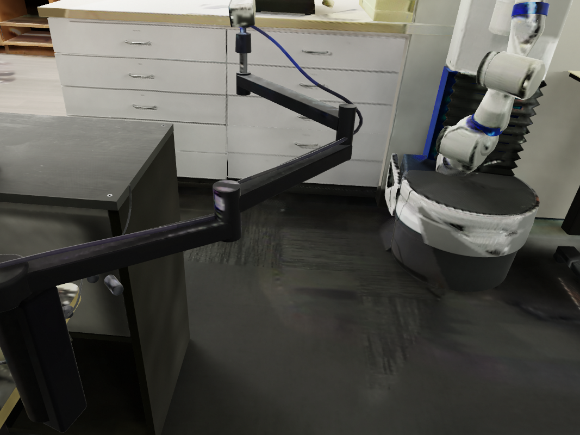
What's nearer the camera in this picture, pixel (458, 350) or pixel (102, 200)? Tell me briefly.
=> pixel (102, 200)
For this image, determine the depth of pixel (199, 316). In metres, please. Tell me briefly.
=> Its depth is about 1.62 meters.
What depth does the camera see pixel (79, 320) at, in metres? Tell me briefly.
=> I'd say 0.96 meters.
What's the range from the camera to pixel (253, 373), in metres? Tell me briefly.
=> The depth is 1.43 meters.
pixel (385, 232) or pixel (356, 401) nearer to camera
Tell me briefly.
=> It looks like pixel (356, 401) is nearer.
